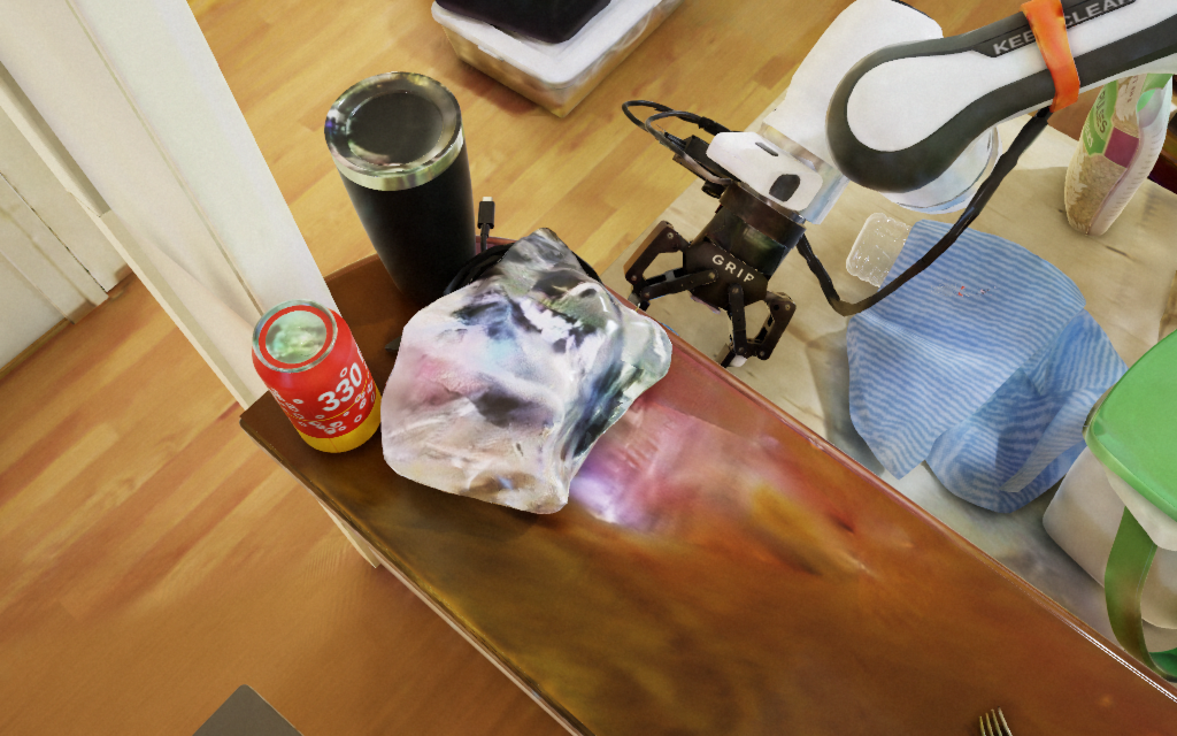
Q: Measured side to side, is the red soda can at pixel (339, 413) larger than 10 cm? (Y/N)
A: N
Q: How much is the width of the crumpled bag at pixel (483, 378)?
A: The width of the crumpled bag at pixel (483, 378) is 15.6 cm.
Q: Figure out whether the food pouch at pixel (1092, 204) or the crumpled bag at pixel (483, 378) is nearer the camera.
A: Checking the crumpled bag at pixel (483, 378) against the food pouch at pixel (1092, 204), the one with less depth is the crumpled bag.
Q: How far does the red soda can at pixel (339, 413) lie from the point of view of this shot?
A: The red soda can at pixel (339, 413) sits 65.3 cm from the camera.
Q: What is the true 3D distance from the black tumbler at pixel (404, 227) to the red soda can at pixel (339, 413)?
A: The black tumbler at pixel (404, 227) and the red soda can at pixel (339, 413) sit about 13.3 cm from each other.
